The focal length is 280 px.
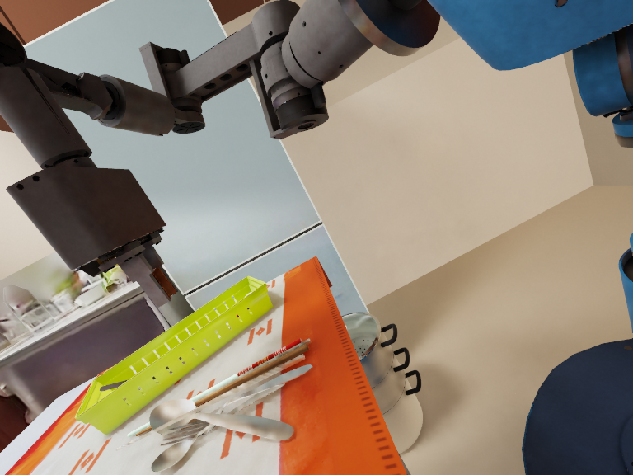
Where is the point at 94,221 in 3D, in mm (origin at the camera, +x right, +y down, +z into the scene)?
(-200, -14, 249)

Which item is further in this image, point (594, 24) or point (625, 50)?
point (625, 50)

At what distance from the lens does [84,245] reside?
24.7 cm

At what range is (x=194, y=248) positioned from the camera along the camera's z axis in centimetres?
96.7

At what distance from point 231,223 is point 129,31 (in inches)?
24.80

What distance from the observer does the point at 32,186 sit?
232 millimetres

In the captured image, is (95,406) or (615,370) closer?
(95,406)

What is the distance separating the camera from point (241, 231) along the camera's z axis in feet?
3.195

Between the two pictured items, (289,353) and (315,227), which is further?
(315,227)

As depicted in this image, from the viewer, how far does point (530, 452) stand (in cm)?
52.6

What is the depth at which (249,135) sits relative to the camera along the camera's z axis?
91.0 centimetres

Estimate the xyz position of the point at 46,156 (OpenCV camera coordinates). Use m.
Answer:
(-0.262, -0.079, 0.268)

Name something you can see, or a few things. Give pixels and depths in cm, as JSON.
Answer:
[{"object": "large steel spoon", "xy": [255, 429], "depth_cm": 24.6}, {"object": "green plastic cutlery tray", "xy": [107, 414], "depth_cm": 37.0}, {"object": "steamer pot", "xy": [402, 420], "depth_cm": 86.0}, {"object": "small steel teaspoon", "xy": [169, 460], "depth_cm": 27.0}, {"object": "steamer tier", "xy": [382, 358], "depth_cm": 83.0}]

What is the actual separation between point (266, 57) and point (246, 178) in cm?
54.0

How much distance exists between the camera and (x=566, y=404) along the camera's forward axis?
0.566 meters

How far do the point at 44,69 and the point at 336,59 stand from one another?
35.2 cm

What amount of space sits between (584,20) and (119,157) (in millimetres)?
1072

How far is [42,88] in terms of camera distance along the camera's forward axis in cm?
27.1
